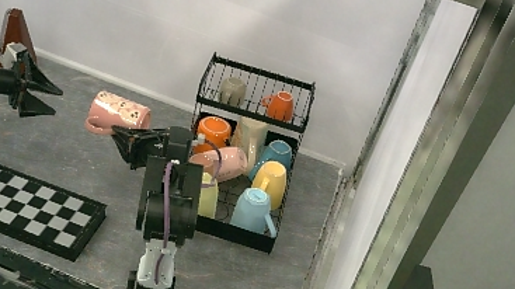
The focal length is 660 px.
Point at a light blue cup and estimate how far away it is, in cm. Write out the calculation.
Position in the image: (250, 204)
Opposite edges: (252, 231), (265, 192)
Apparent size = sqrt((265 - 252)^2 + (231 - 192)^2) = 41 px
True size: about 9.3 cm
Distance from the camera = focal length * true size / apparent size = 660 * 9.3 / 41 = 149.7 cm
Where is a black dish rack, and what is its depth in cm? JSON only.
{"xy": [209, 229], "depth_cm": 149.9}
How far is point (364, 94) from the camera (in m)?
1.72
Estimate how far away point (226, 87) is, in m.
1.58
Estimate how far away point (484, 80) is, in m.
0.51
